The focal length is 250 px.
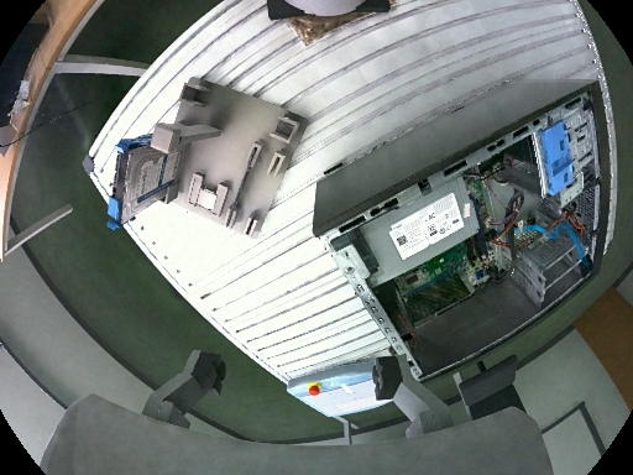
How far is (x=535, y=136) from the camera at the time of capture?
0.17 metres

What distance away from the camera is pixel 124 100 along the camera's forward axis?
0.31 metres

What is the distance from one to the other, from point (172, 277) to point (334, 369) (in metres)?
0.45

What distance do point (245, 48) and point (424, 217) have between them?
341mm

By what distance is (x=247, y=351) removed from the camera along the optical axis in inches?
22.80

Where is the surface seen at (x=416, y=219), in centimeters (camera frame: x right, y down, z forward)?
(9.9, -1.8, 23.3)

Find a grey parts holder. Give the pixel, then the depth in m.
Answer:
(212, 131), 0.305 m

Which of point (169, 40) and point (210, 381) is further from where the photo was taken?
point (169, 40)

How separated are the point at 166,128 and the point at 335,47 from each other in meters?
0.27

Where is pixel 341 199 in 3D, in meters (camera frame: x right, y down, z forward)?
(0.026, -0.038, 0.248)

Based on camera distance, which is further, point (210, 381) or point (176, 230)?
point (176, 230)

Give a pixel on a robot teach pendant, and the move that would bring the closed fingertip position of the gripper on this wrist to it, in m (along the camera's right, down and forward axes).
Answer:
[328,385], offset (0.040, 0.324, 0.458)

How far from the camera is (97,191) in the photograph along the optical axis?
3.942 feet

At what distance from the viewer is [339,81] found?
308 mm

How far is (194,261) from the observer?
45.9 cm

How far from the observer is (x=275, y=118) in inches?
13.01

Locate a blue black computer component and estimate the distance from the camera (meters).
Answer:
(151, 165), 0.265 meters

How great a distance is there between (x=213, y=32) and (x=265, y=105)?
160 mm

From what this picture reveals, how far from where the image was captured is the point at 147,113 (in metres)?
0.32
